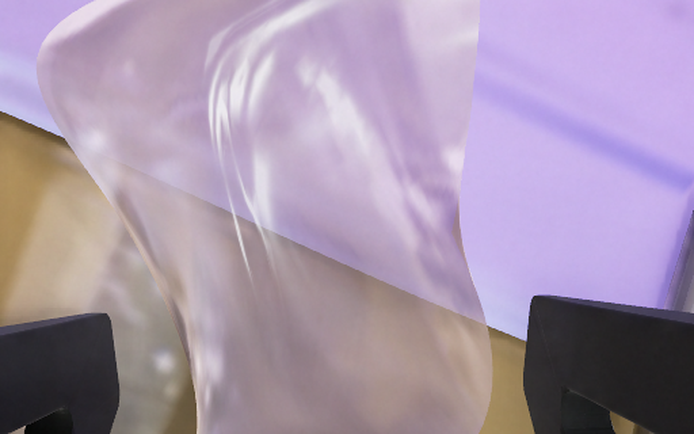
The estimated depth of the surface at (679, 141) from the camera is 4 inches.
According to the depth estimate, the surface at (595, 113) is 4 inches from the camera.
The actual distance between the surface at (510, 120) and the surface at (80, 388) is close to 3 inches.
